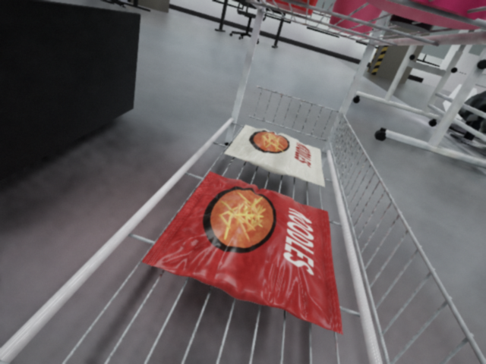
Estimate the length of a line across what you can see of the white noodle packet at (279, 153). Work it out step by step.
Real span ≈ 18.0 cm
Edges: (234, 138), (321, 167)
Apparent span = √((321 - 234)² + (167 - 138)²) = 92 px
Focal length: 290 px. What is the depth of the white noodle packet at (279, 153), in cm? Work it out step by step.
Depth = focal length · real span / apparent span = 290 · 18.0 / 92 = 56.7 cm
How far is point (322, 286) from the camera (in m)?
0.28
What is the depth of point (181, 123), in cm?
83.5
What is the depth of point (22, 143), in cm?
38.7
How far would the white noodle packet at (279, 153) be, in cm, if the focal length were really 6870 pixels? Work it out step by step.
Depth = focal length · real span / apparent span = 6870 · 18.0 / 92 = 1344.1 cm
